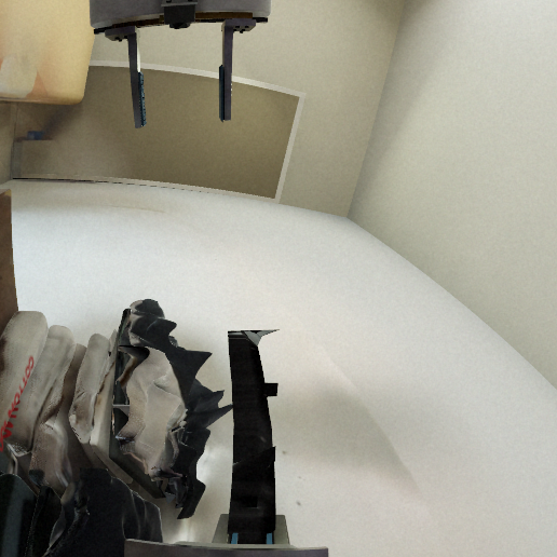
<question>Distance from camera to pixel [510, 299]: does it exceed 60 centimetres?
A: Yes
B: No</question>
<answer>A: Yes</answer>
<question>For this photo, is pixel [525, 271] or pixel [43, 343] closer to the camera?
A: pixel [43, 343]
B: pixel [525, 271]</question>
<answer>A: pixel [43, 343]</answer>
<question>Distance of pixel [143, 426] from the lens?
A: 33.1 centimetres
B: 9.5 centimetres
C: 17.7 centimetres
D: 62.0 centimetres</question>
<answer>A: 33.1 centimetres</answer>
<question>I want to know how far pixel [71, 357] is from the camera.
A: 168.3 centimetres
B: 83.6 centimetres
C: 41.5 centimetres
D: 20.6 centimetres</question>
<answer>C: 41.5 centimetres</answer>
